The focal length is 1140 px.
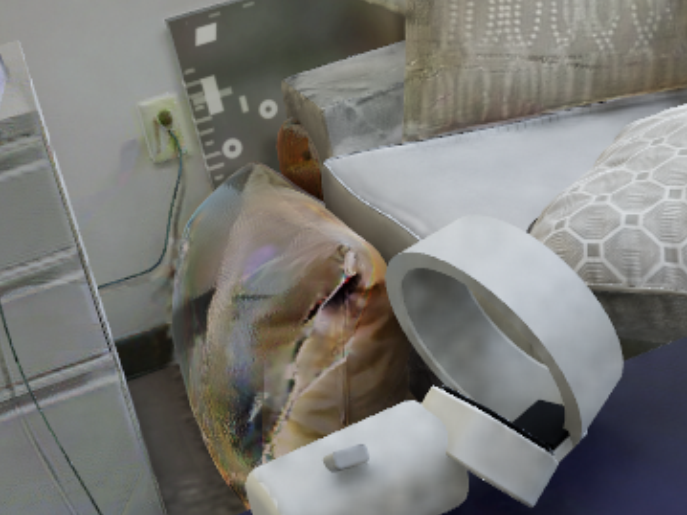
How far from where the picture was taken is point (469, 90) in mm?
1678

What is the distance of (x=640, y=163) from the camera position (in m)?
1.049

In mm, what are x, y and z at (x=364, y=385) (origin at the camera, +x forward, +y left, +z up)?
(1476, -27, -167)

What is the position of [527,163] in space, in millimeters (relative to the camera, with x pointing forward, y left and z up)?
(1544, -245, 125)

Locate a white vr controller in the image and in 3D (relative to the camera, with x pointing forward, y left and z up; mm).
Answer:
[335,512], at (350, 2, -79)

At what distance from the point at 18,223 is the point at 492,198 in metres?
0.588

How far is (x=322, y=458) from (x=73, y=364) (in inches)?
45.39

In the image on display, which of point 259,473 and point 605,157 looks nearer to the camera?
point 259,473

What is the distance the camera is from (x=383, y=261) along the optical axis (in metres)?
1.534

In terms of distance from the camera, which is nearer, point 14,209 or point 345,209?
point 14,209

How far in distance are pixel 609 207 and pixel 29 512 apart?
3.005 feet

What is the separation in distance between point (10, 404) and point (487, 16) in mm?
857

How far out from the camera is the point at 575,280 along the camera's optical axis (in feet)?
1.241

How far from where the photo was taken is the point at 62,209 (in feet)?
4.550

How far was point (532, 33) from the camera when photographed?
165.9cm

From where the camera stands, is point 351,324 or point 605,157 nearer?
point 605,157

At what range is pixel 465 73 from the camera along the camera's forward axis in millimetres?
1671

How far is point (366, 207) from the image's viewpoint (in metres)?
1.566
